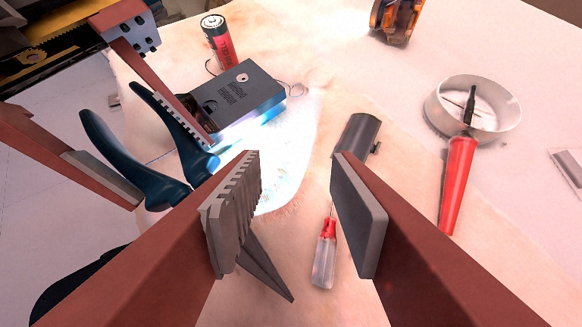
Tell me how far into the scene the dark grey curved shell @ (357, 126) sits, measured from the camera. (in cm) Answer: Approximately 20.1 cm.
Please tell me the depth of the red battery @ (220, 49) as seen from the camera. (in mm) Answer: Approximately 229 mm.
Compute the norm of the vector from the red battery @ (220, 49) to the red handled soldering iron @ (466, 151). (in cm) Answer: Approximately 30.9 cm.
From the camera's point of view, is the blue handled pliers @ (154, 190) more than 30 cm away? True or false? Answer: False.
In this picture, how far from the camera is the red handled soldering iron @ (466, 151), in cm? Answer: Approximately 17.4 cm.
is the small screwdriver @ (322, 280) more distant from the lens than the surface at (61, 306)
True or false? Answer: True.
